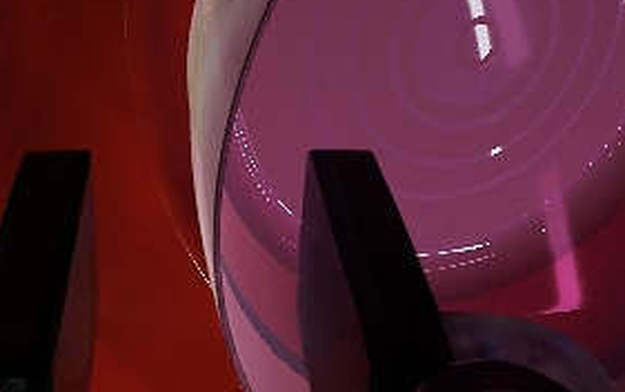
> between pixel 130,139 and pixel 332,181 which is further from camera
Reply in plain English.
Pixel 130,139 sits farther back.
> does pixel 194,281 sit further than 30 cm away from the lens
no
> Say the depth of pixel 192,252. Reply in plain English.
Approximately 14.8 cm.
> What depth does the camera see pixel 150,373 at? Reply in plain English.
Maybe 14.9 cm.
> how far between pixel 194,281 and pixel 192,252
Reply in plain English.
Roughly 0.5 cm in a straight line.
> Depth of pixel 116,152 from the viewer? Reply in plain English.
13.3 cm.
